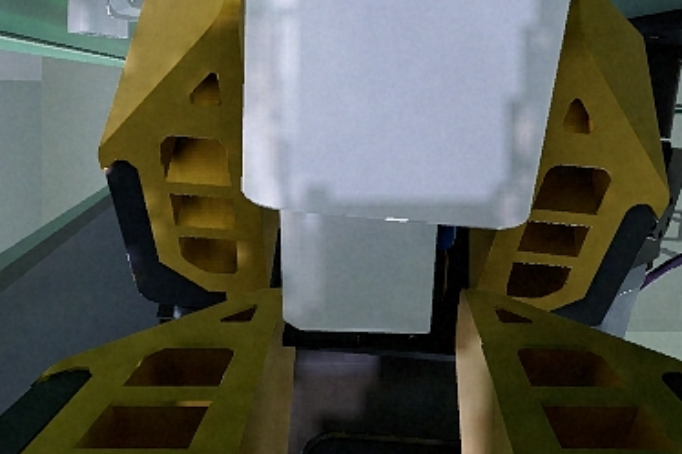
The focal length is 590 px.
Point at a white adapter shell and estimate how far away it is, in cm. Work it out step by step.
Location: (363, 55)
Endpoints: (244, 69), (550, 97)
Span in pixels = √((550 - 244)² + (97 - 69)²) = 307 px
Real span ≈ 3.6 cm
Depth = focal length · real span / span in pixels = 590 · 3.6 / 307 = 6.9 cm
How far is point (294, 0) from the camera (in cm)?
6.5
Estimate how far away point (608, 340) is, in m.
0.076
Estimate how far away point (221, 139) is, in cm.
9.0
